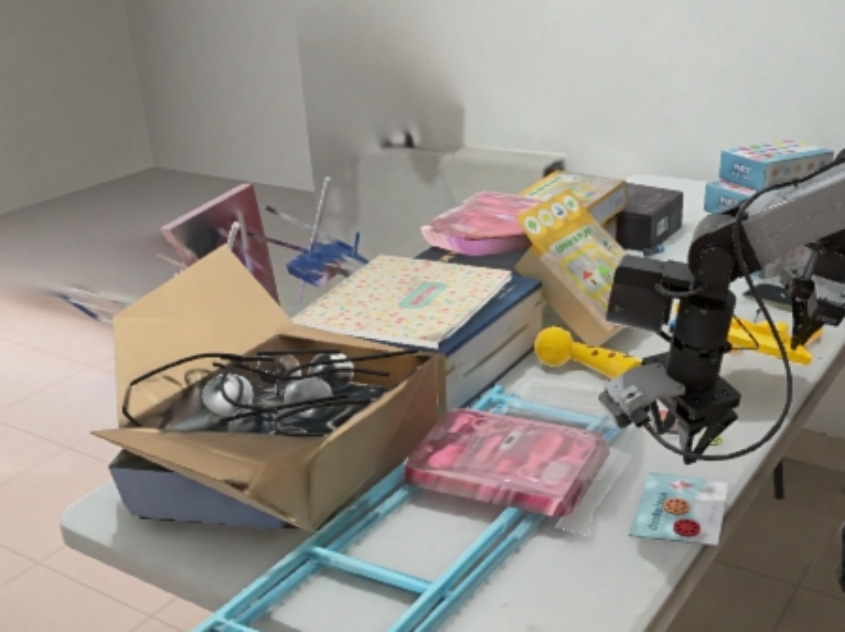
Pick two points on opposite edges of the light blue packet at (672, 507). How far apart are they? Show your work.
Physical span ≈ 9.4 cm
Edges: (640, 504), (722, 514)
Span in the image = √((722 − 640)² + (514 − 504)²) = 83 px
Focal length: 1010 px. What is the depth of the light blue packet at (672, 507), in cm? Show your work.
Depth = focal length × physical span / span in the image = 1010 × 9.4 / 83 = 114.4 cm
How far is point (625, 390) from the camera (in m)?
1.043
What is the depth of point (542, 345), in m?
1.499
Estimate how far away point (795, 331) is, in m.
1.414
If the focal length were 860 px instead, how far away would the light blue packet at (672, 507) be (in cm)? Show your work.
Depth = focal length × physical span / span in the image = 860 × 9.4 / 83 = 97.4 cm
